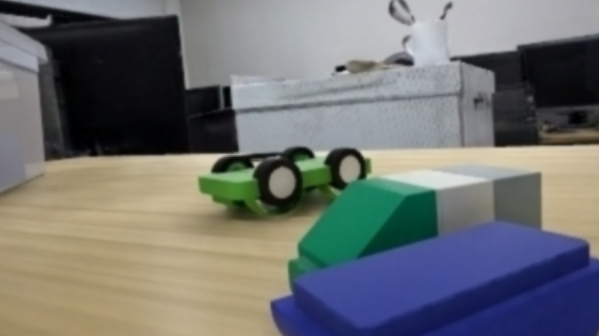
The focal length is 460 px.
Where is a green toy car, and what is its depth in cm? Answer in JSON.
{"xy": [236, 170], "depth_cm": 27.2}
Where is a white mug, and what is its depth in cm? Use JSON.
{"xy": [433, 45], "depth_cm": 82.9}
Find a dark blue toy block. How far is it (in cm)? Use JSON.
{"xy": [436, 309], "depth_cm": 7.2}
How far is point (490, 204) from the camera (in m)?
0.129
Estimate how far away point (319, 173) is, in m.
0.260
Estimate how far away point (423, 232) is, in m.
0.119
